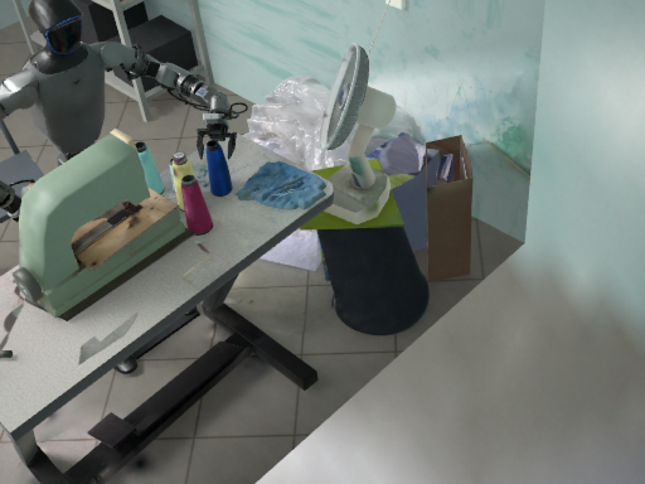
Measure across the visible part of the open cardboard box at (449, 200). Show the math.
Real size ≈ 49.6 cm
Edges: (447, 137), (452, 277)
Size in pixels = sqrt((452 - 447)^2 + (277 - 137)^2) = 140 px
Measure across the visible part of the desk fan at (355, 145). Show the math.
Real size ≈ 51.9 cm
Edges: (350, 221), (363, 48)
Size in pixels = sqrt((363 - 350)^2 + (221 - 48)^2) = 173 px
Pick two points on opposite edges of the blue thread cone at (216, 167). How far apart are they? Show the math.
Real size ≈ 16.9 cm
Edges: (211, 140), (223, 196)
Size in pixels = sqrt((223 - 211)^2 + (196 - 140)^2) = 57 px
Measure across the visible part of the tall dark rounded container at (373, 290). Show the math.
Real size ≈ 30.0 cm
Edges: (332, 287), (419, 267)
Size in pixels = sqrt((419 - 332)^2 + (287 - 267)^2) = 89 px
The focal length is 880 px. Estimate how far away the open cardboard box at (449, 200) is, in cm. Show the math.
Depth = focal length * real size / size in pixels = 880 * 49.6 / 140 = 311.8 cm
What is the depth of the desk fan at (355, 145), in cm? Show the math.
Depth = focal length * real size / size in pixels = 880 * 51.9 / 173 = 264.0 cm
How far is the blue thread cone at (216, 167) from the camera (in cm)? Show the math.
Depth = focal length * real size / size in pixels = 880 * 16.9 / 57 = 260.9 cm
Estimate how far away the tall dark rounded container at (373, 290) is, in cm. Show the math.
Depth = focal length * real size / size in pixels = 880 * 30.0 / 89 = 296.6 cm
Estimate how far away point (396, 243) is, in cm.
279.6
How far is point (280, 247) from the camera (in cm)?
335.7
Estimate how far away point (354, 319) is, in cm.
298.8
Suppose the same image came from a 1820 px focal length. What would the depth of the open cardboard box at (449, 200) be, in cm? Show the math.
Depth = focal length * real size / size in pixels = 1820 * 49.6 / 140 = 644.8 cm
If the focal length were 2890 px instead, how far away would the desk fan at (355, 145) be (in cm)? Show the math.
Depth = focal length * real size / size in pixels = 2890 * 51.9 / 173 = 867.0 cm
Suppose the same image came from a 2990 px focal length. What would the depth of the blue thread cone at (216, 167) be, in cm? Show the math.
Depth = focal length * real size / size in pixels = 2990 * 16.9 / 57 = 886.5 cm
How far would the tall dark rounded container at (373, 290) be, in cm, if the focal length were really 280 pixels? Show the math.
Depth = focal length * real size / size in pixels = 280 * 30.0 / 89 = 94.4 cm
